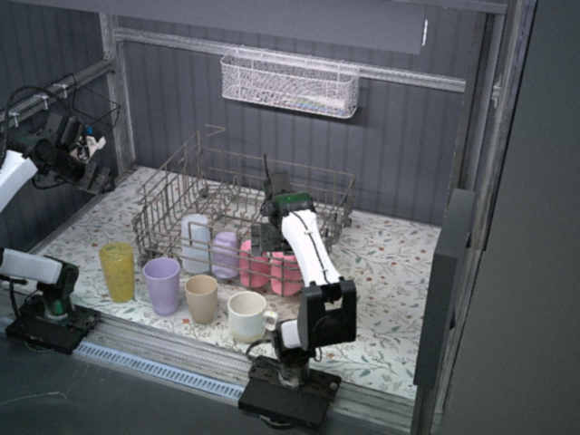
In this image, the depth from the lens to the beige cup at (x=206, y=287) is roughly 1.7 m.
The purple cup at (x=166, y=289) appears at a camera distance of 1.7 m.
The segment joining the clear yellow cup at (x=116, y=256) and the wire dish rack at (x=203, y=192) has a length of 0.5 m.
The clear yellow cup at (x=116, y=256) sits 1.8 m from the camera.
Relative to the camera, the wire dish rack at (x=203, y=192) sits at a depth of 2.1 m.
